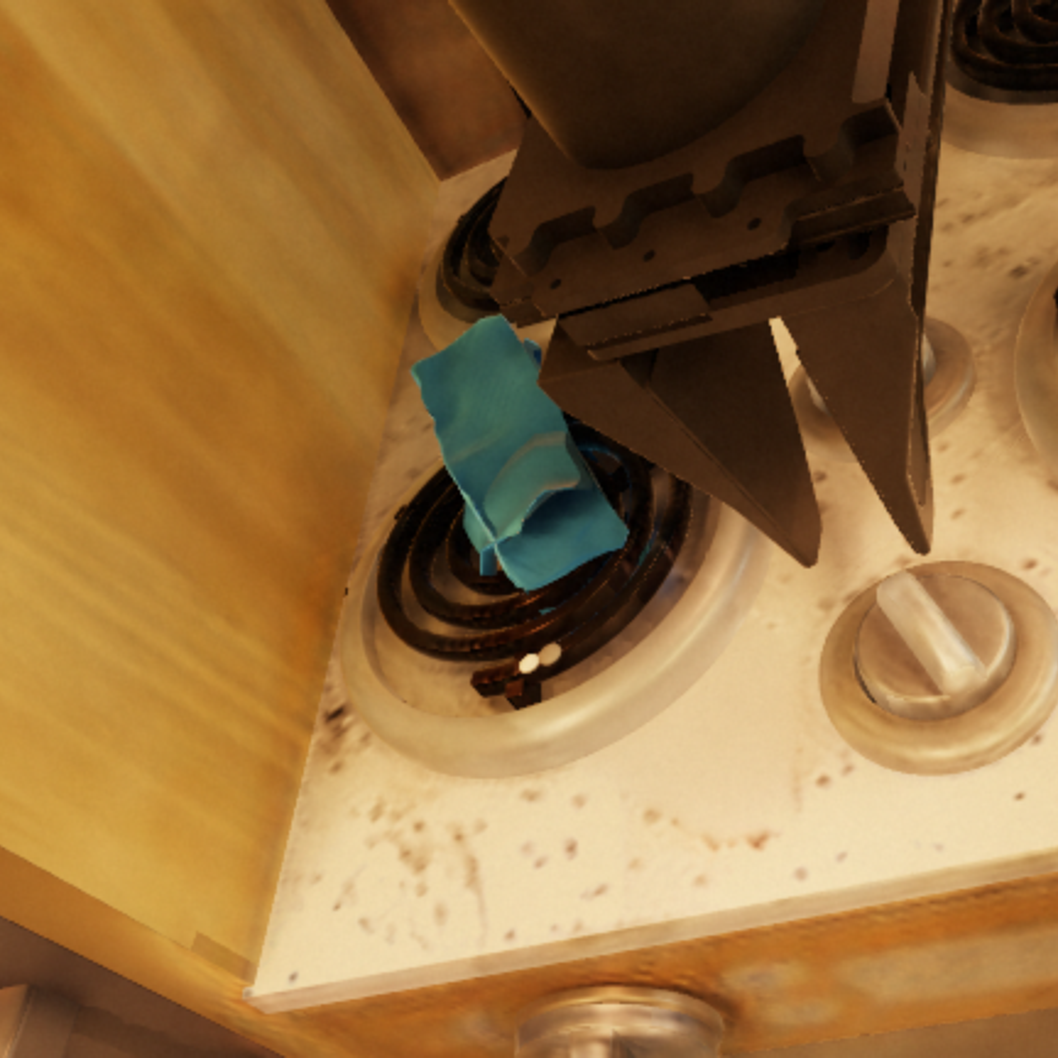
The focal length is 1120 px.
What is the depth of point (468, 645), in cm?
29.5
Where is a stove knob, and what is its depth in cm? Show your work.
Pixel: (941, 645)
Edge pixels: (854, 642), (1013, 651)
Size in the image = √((1013 - 854)² + (651 - 642)²) = 159 px
Real size ≈ 3.4 cm
Depth = focal length × real size / size in the image = 1120 × 3.4 / 159 = 23.9 cm
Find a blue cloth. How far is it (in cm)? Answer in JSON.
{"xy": [491, 385], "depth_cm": 32.6}
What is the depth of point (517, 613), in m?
0.298
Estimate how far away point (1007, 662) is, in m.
0.236
